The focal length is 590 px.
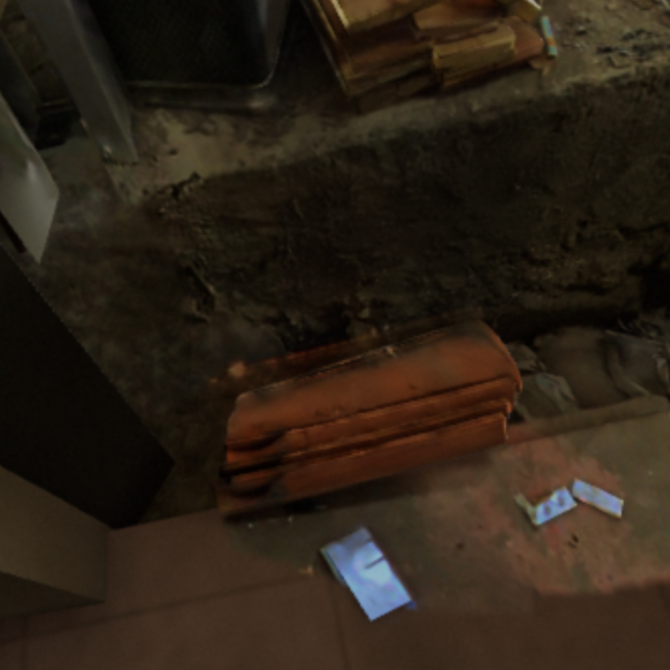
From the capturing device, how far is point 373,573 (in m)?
0.57

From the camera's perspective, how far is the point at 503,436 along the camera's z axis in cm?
55.3

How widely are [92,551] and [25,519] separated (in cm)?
13.0

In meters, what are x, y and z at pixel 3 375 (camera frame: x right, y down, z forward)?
(-0.228, 0.029, 0.398)

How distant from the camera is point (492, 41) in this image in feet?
1.73

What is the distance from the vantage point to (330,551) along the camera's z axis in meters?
0.58

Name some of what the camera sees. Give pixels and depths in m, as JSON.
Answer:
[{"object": "paper slip", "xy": [361, 547], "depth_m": 0.585}, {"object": "roof tiles", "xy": [245, 494], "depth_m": 0.573}]

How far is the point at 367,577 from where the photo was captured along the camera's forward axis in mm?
571

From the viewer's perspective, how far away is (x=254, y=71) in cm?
54.3

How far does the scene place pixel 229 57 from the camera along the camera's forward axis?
1.740 ft

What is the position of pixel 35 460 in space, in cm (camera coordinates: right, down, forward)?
(-23.8, 10.1, 46.0)

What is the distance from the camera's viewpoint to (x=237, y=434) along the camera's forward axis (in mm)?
608
